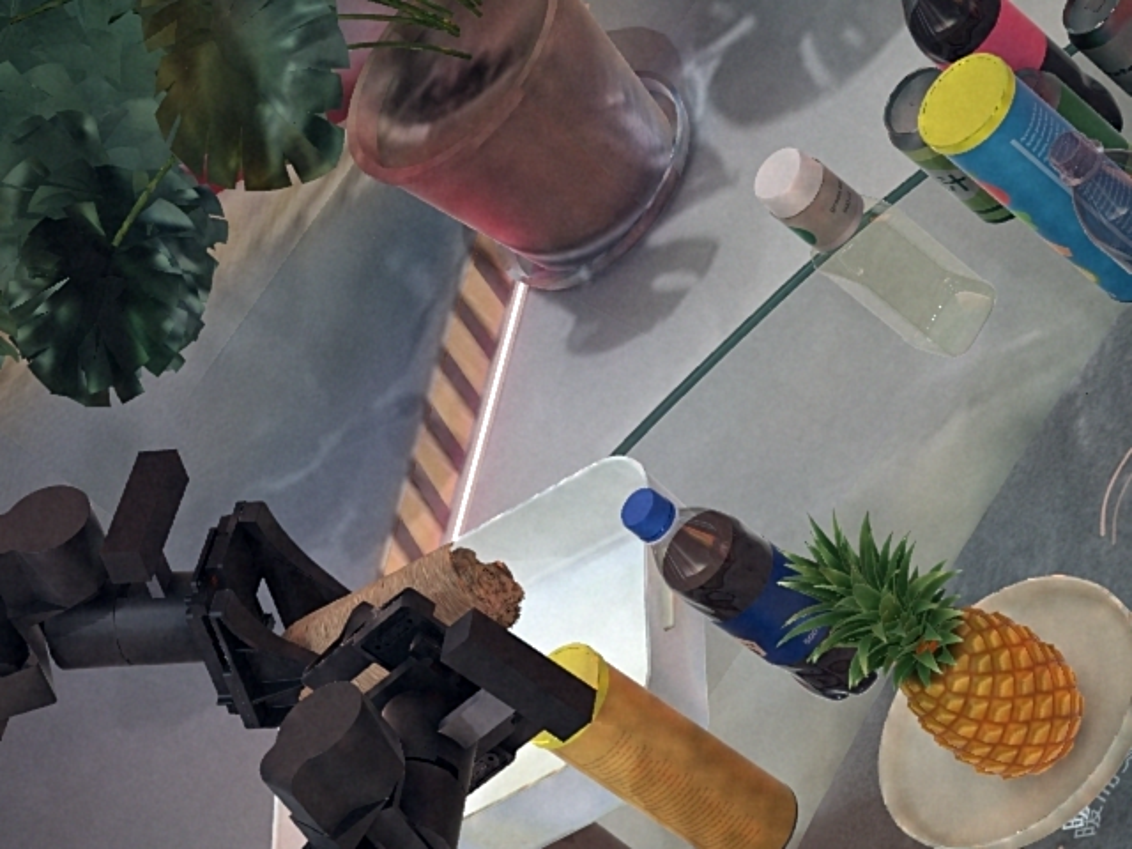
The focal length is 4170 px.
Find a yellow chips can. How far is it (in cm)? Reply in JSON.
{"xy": [630, 733], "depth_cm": 262.1}
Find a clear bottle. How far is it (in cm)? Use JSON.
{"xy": [901, 262], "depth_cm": 278.1}
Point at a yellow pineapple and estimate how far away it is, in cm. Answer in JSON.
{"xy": [1001, 715], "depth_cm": 251.7}
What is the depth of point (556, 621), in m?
2.994
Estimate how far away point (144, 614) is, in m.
2.534
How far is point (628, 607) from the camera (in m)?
2.945
